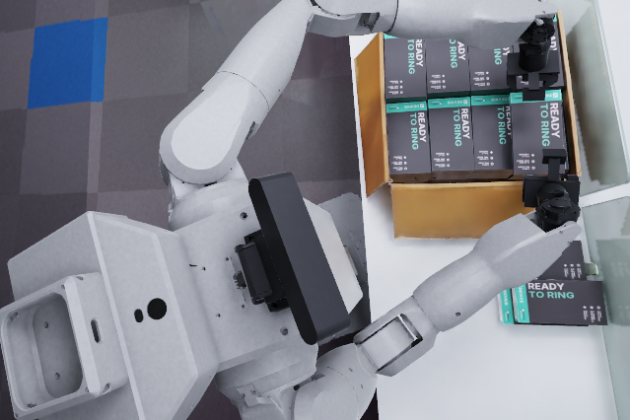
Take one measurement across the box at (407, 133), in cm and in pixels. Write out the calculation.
True size ≈ 20.0 cm
Edge pixels: (406, 102), (410, 175)
Size in pixels = sqrt((410 - 406)^2 + (175 - 102)^2) = 73 px
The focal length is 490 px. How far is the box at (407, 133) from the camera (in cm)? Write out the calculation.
Depth = focal length * true size / size in pixels = 490 * 20.0 / 73 = 134.2 cm
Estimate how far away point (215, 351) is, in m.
0.595
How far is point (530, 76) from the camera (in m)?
1.065
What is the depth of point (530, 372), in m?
1.273
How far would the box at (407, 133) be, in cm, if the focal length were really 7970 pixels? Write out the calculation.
Depth = focal length * true size / size in pixels = 7970 * 20.0 / 73 = 2183.6 cm
